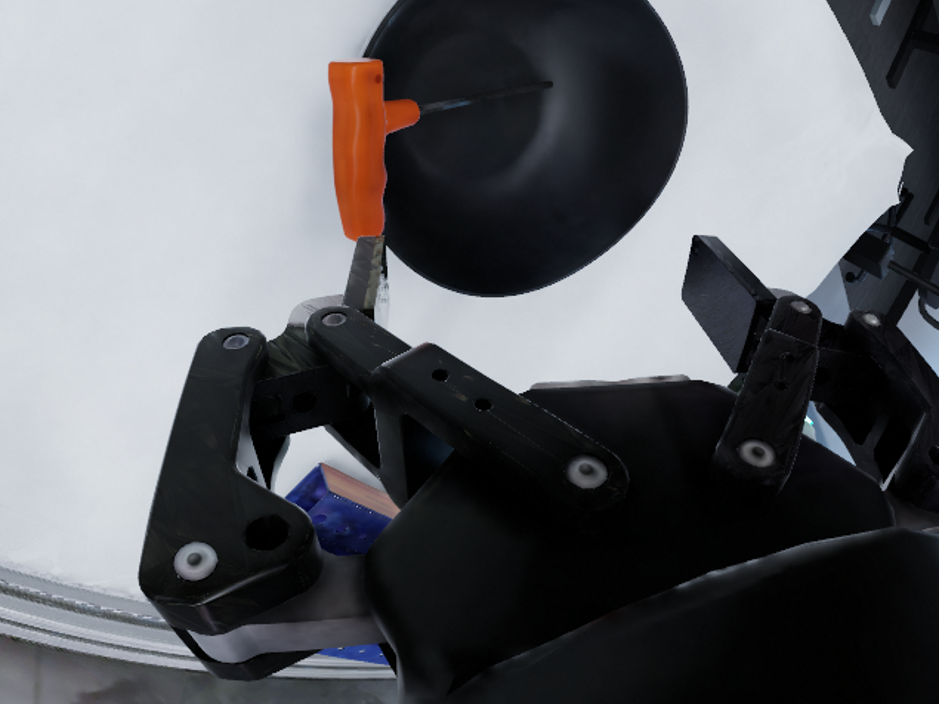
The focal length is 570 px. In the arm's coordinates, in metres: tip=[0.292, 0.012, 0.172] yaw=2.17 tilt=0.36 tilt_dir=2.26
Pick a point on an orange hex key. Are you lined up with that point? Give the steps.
Orange hex key: pixel (355, 172)
Going straight down, the gripper lands at: (383, 138)
Offset right in the picture ≈ -0.034 m
Offset up in the picture ≈ 0.006 m, after correcting for the viewing angle (in raw pixels, the point is below the landing spot)
Picture right, in the arm's axes = (cos(yaw), sin(yaw)) = (cos(2.17), sin(2.17)) = (-0.564, 0.826)
Picture up, in the arm's axes = (-sin(yaw), cos(yaw)) = (-0.826, -0.564)
Move = offset right × picture right + offset up × picture up = -0.034 × (-0.564, 0.826) + 0.006 × (-0.826, -0.564) = (0.014, -0.031) m
Target = tip + move = (0.292, 0.012) + (0.014, -0.031) = (0.306, -0.019) m
Distance to move = √(0.014² + (-0.031)²) = 0.034 m
Lined up (within 0.02 m)? 0.034 ≥ 0.02, so no
